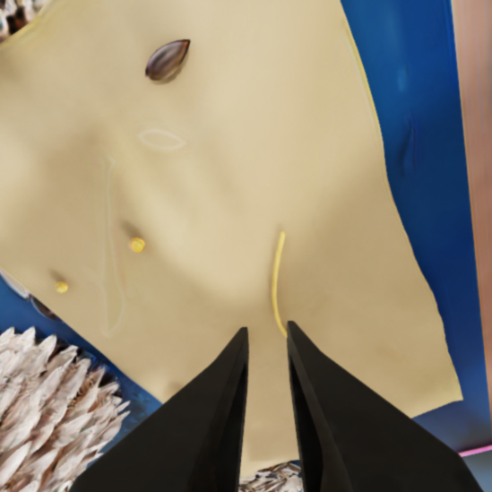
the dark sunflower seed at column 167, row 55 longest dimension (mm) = 21
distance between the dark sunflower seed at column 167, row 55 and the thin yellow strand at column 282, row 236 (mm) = 85
